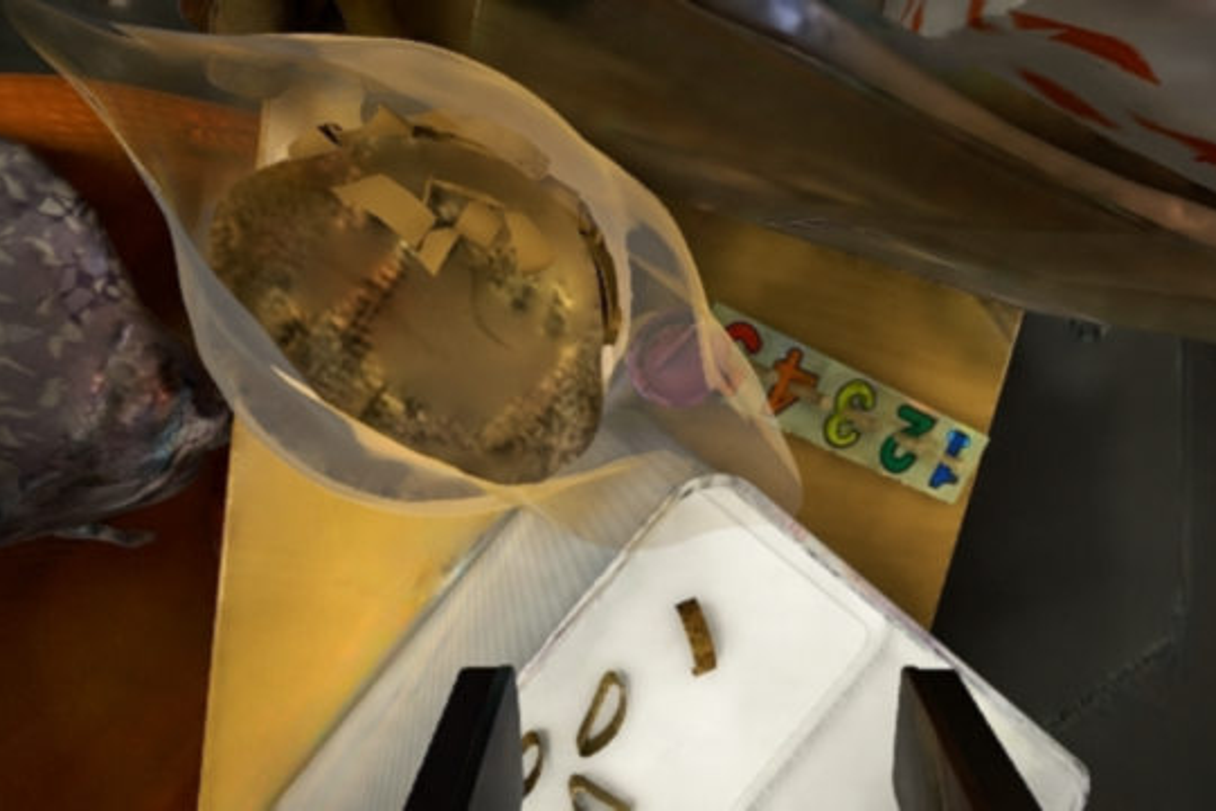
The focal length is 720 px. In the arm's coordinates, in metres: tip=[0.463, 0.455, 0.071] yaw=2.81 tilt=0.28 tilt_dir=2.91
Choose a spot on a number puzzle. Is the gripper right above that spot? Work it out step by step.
Number puzzle: at (789, 381)
Going straight down, the gripper lands at: (555, 415)
Gap right in the image ≈ 0.148 m
Gap up in the image ≈ -0.022 m, ignoring height (the point only appears above the landing spot because of the viewpoint)
Image right, in the arm's axes = (cos(yaw), sin(yaw)) = (cos(2.81), sin(2.81)) = (-0.946, 0.326)
Image up, in the arm's axes = (-sin(yaw), cos(yaw)) = (-0.326, -0.946)
Move = gap right × image right + gap up × image up = 0.148 × (-0.946, 0.326) + (-0.022) × (-0.326, -0.946) = (-0.133, 0.069) m
Goal = tip + move = (0.463, 0.455) + (-0.133, 0.069) = (0.330, 0.524) m
Distance to move = √((-0.133)² + 0.069²) = 0.150 m
Lined up (within 0.02 m)? 0.150 ≥ 0.02, so no
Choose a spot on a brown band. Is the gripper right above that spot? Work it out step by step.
Brown band: at (615, 726)
Going straight down, the gripper lands at: (555, 415)
Gap right in the image ≈ 0.042 m
Gap up in the image ≈ -0.230 m
Image right, in the arm's axes = (cos(yaw), sin(yaw)) = (cos(2.81), sin(2.81)) = (-0.946, 0.326)
Image up, in the arm's axes = (-sin(yaw), cos(yaw)) = (-0.326, -0.946)
Move = gap right × image right + gap up × image up = 0.042 × (-0.946, 0.326) + (-0.230) × (-0.326, -0.946) = (0.035, 0.231) m
Goal = tip + move = (0.463, 0.455) + (0.035, 0.231) = (0.498, 0.686) m
Distance to move = √(0.035² + 0.231²) = 0.234 m
Lined up (within 0.02 m)? 0.234 ≥ 0.02, so no
